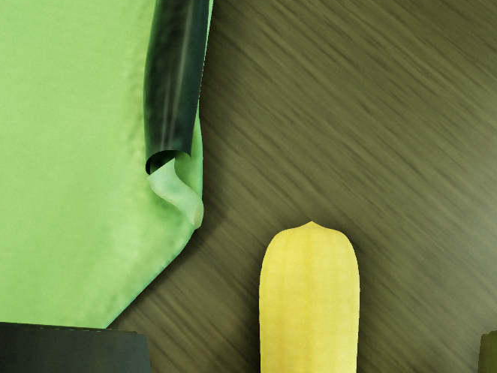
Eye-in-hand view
Q: Find the gripper-frame vertical offset from the pointing axis to the surface at (178, 14). I need it in metres. Return JSON. Use signs: + is up.
A: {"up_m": 0.047}
Q: For the next grasp on the surface at (178, 14), shift left or shift right? Return JSON.
A: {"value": "left"}
Q: How far does the arm still need to advance before the fingertips are even with the surface at (178, 14)? I need it in metres. Return JSON.
A: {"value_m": 0.044}
